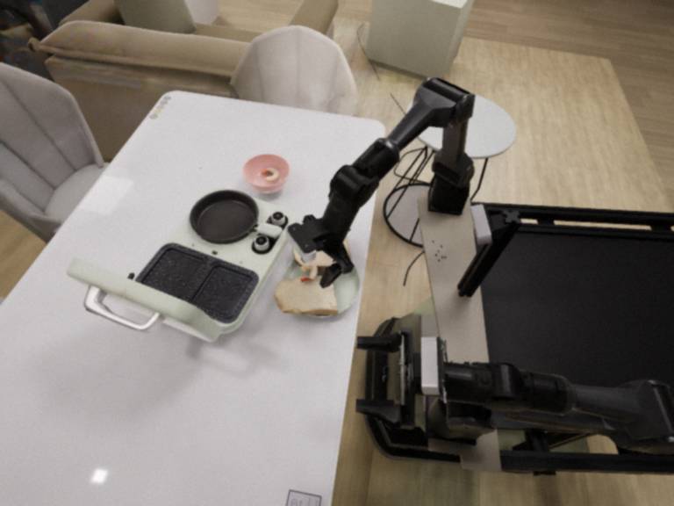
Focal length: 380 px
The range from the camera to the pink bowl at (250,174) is 42.9 inches.
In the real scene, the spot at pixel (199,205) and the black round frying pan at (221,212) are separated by 2.1 inches, point to point.
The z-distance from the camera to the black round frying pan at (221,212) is 38.2 inches.
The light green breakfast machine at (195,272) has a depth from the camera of 33.8 inches.
